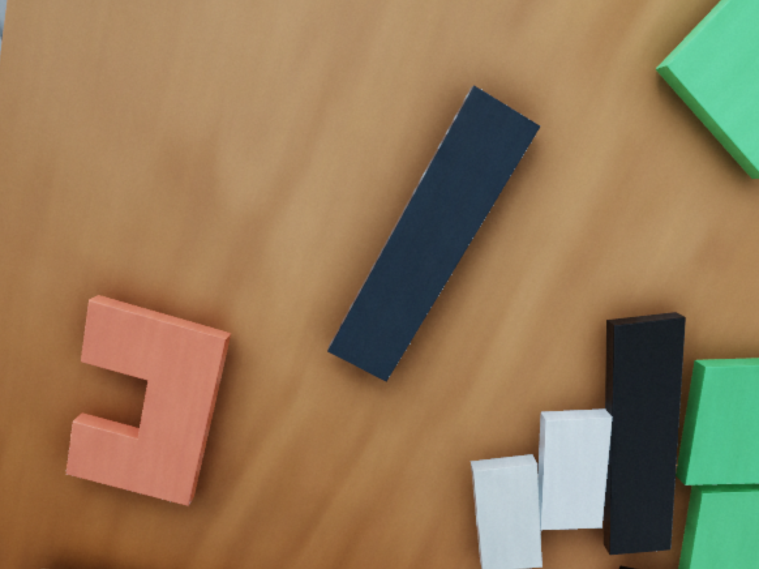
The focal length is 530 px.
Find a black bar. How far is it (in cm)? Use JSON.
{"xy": [638, 428], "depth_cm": 12.0}
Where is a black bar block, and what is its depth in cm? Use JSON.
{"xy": [450, 223], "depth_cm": 10.6}
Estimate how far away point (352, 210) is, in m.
0.11
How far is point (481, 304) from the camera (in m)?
0.12
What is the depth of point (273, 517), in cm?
13.5
